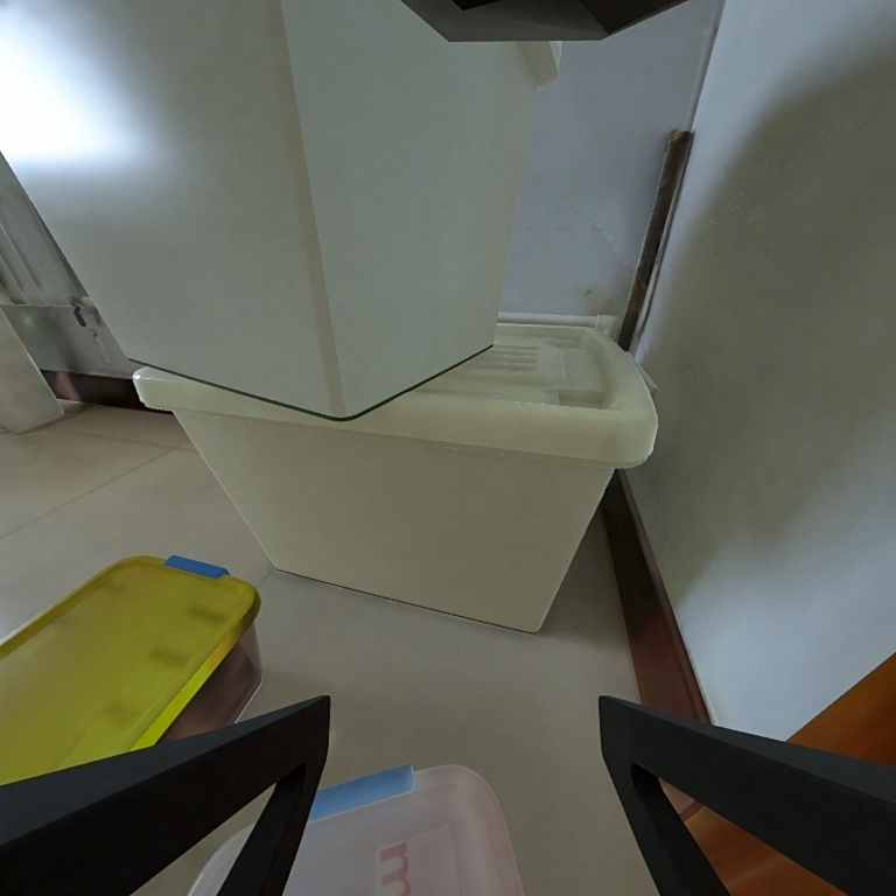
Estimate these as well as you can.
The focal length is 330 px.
sideways and up-down end effector shift to the spot at pixel (341, 410) = left by 88 millimeters / up by 125 millimeters
jaw alignment to the small clear box near (328, 800) = left by 86 millimeters / down by 149 millimeters
left-right and up-down from the gripper's centerline to the spot at pixel (348, 386) = left by 80 millimeters / up by 141 millimeters
Up/down (gripper camera) from the tool axis to the spot at pixel (152, 139) = up
